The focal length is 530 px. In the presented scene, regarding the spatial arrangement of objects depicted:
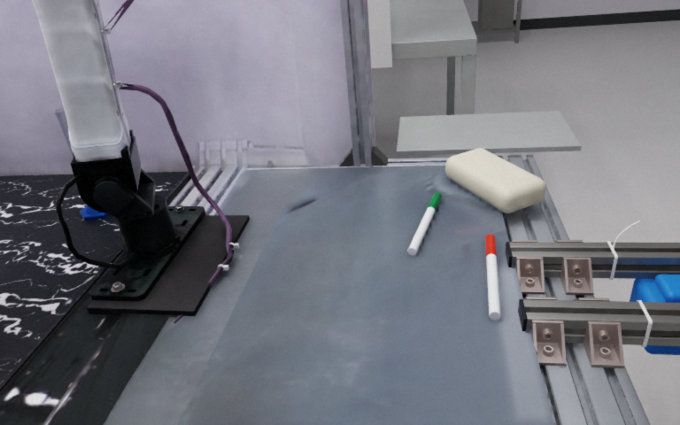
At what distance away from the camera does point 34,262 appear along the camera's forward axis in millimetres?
704

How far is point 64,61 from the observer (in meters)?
0.531

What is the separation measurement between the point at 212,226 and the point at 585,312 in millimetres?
475

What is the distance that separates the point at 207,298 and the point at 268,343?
111mm

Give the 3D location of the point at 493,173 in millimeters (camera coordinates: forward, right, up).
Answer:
(725, 211, 53)

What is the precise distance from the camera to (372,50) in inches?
62.74

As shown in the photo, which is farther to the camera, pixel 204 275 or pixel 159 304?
pixel 204 275

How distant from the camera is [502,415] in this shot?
434mm

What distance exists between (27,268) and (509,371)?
60.8cm

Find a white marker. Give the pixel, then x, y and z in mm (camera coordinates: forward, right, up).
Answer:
[491,251], at (613, 177, -45)

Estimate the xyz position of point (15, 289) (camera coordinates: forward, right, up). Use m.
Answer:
(0.655, -0.403, -0.095)

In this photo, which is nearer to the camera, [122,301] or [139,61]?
[122,301]

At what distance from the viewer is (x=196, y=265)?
651 millimetres

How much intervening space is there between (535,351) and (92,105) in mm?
510

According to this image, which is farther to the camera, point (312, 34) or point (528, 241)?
point (312, 34)

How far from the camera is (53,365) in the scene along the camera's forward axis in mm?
536

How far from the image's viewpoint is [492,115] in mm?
1006

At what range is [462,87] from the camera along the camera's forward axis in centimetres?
162.3
